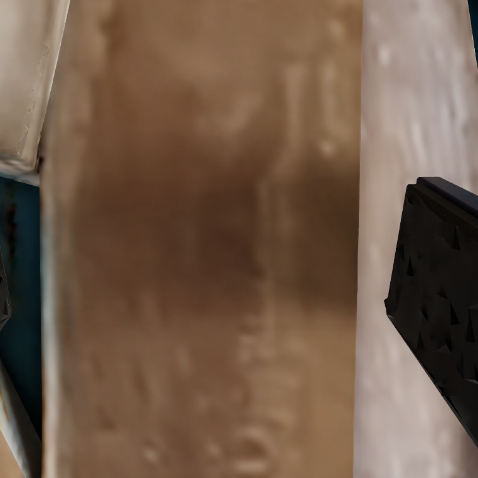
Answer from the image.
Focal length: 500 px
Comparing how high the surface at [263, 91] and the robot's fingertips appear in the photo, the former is higher.
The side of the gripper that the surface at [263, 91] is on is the right.
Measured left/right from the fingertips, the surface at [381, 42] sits 0.041 m to the right.
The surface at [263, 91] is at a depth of 0.094 m.
